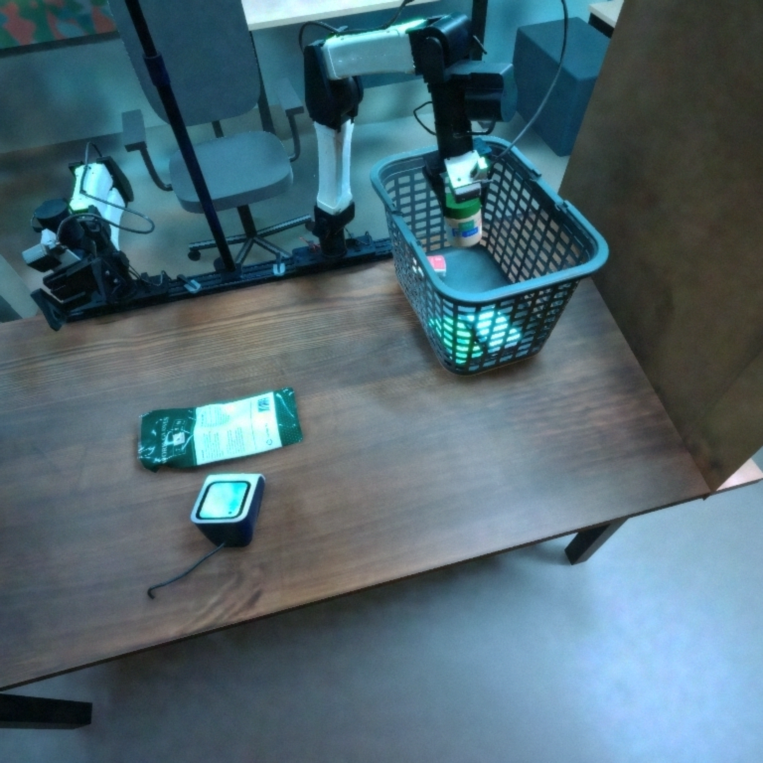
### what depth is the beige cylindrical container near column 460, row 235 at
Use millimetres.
894

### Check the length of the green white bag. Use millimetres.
299

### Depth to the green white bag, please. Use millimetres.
899

